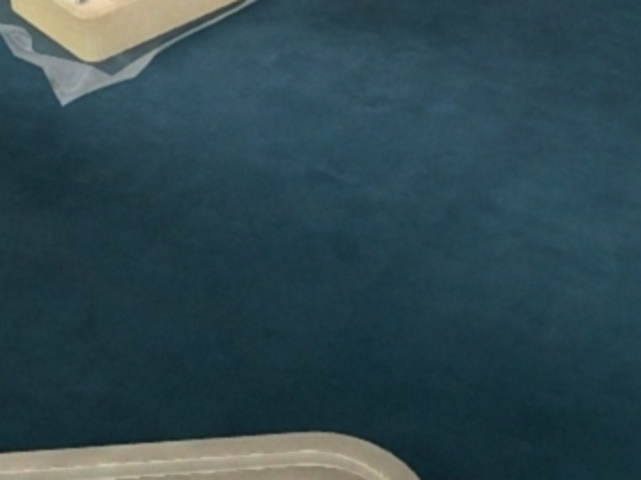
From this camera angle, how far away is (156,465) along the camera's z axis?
1.053 ft

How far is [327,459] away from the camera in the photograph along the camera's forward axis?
324 mm

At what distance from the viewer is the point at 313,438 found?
32.5 centimetres

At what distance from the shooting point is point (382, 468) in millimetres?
319

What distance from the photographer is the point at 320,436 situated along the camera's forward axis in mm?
326

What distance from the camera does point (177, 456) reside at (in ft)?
1.054

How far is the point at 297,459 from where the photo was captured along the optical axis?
32.4cm

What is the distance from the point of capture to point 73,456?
1.053 ft
